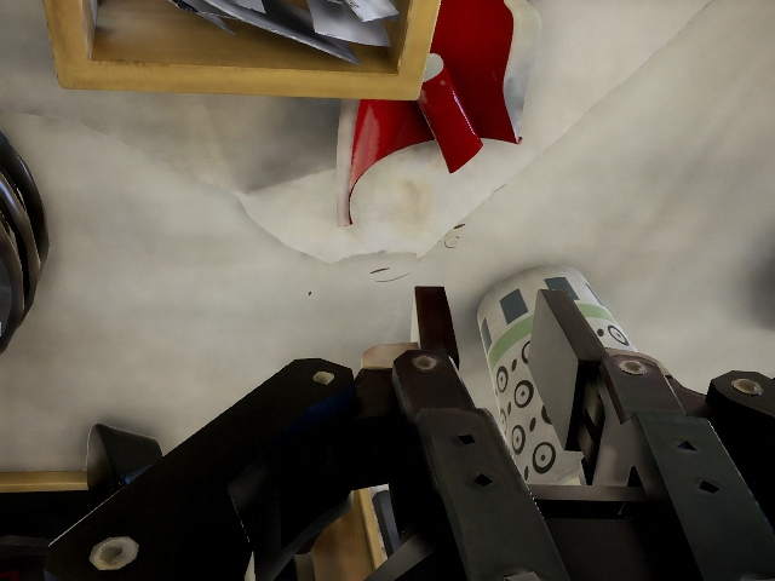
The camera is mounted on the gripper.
Q: Left or right of the gripper: pixel (x=688, y=369)?
[a] right
[b] left
A: [a]
Q: Left or right of the gripper: pixel (x=126, y=418)?
[a] left
[b] right
A: [a]
Q: Left or right of the gripper: pixel (x=558, y=252)?
[a] left
[b] right
A: [b]
